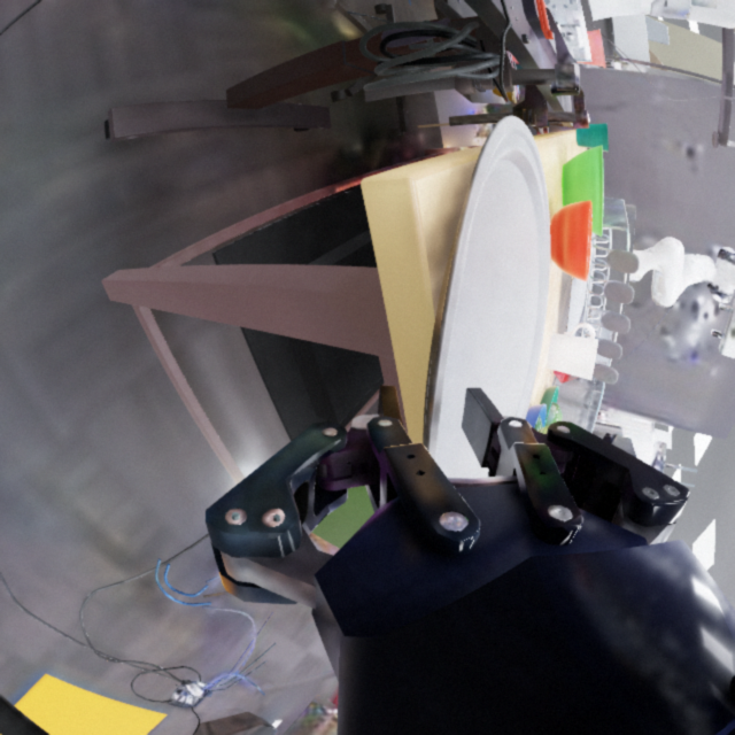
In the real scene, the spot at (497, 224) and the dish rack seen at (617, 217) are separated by 0.576 meters, point to point.
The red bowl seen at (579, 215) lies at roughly 0.373 meters from the camera.
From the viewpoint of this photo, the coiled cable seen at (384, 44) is 0.292 meters away.
